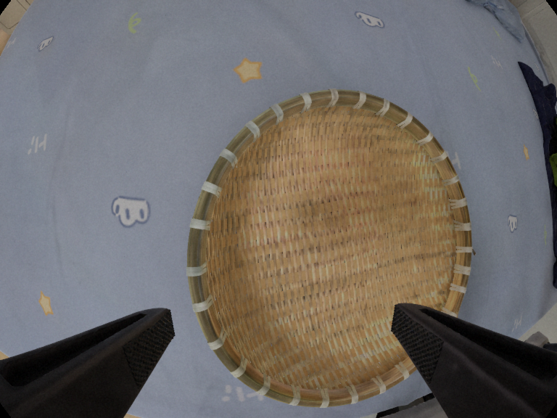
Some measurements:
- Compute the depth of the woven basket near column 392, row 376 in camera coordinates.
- about 0.163 m
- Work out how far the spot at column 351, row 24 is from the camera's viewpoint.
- about 0.266 m
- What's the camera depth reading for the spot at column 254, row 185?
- about 0.218 m
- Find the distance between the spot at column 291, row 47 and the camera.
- about 0.253 m
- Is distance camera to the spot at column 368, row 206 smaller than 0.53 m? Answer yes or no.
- yes
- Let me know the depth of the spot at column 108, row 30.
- about 0.224 m
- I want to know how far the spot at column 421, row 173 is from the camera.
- about 0.230 m
